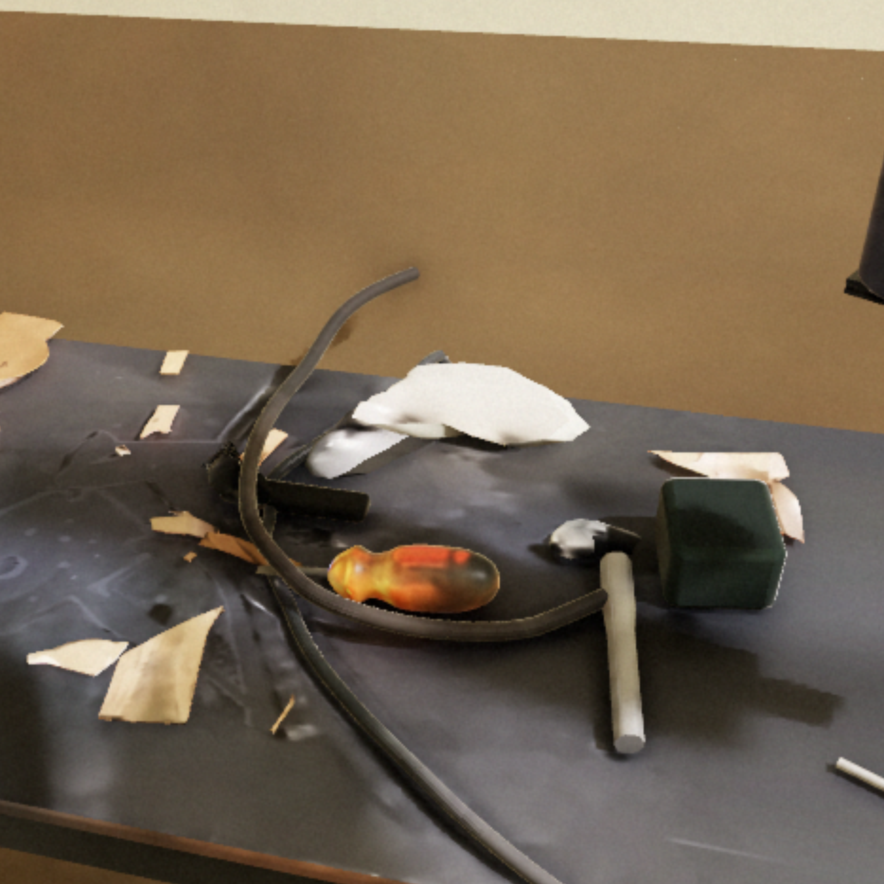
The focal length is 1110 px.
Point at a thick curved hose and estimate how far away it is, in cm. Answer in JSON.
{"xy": [305, 366], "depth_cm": 58.5}
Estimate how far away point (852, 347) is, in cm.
63.7
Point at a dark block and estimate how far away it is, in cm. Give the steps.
Pixel: (727, 566)
Endpoints: (655, 543), (783, 543)
Size in pixels = 783 − 655 = 128 px
True size ≈ 5.7 cm
Depth = focal length × true size ÷ size in pixels = 1110 × 5.7 ÷ 128 = 49.4 cm
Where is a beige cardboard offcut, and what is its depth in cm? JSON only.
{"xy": [137, 689], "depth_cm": 45.1}
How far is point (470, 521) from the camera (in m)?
0.529
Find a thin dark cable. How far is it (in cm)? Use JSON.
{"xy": [529, 871], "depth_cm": 37.5}
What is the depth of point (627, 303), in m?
0.656
